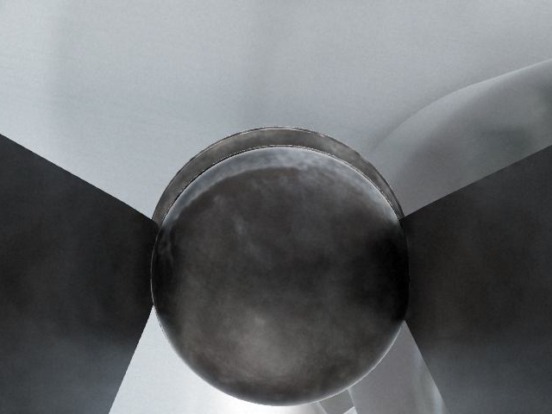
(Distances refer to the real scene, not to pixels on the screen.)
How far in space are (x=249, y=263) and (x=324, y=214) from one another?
14 mm

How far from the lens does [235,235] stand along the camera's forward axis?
0.065 metres

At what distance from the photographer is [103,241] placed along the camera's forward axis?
0.053 metres

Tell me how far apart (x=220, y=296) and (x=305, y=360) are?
1.7cm

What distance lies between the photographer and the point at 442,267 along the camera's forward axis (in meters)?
0.058

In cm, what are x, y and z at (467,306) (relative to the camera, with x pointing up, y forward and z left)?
(-1.3, 5.2, -2.4)

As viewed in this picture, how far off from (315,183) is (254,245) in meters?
0.014

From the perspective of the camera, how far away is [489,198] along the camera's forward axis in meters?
0.047

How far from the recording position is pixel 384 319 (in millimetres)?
67

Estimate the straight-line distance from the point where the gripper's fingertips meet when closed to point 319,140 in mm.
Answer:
26

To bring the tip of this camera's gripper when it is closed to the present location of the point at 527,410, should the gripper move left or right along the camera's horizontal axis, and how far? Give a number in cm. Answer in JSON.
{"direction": "right", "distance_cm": 2.7}

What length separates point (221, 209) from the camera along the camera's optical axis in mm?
66

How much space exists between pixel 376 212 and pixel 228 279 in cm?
2.7

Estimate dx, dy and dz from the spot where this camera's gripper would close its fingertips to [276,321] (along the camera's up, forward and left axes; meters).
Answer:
(-0.011, -0.017, -0.002)

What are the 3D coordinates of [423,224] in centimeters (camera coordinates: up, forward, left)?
(-0.3, 6.4, -2.3)

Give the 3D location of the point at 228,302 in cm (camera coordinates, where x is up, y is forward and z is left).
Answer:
(-1.5, 6.4, 0.8)

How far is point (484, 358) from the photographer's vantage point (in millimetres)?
49

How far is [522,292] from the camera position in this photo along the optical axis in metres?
0.042

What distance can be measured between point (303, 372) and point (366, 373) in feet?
0.040

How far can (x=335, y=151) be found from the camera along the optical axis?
0.293 feet

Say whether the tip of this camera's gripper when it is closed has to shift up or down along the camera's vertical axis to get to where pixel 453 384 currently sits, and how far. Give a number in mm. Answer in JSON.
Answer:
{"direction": "down", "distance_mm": 17}
